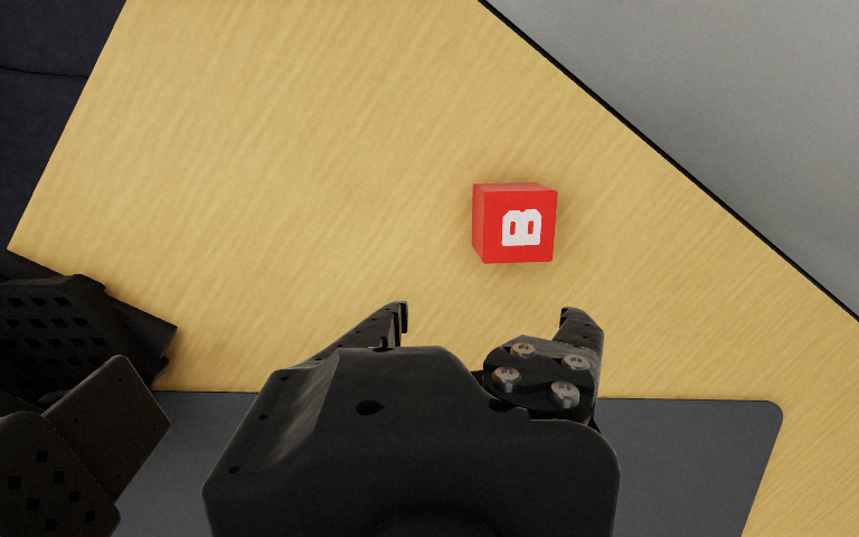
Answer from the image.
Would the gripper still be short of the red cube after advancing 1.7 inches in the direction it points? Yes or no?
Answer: No
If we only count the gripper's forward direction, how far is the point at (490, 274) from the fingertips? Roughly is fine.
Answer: 2 inches
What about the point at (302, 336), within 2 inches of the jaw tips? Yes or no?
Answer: No
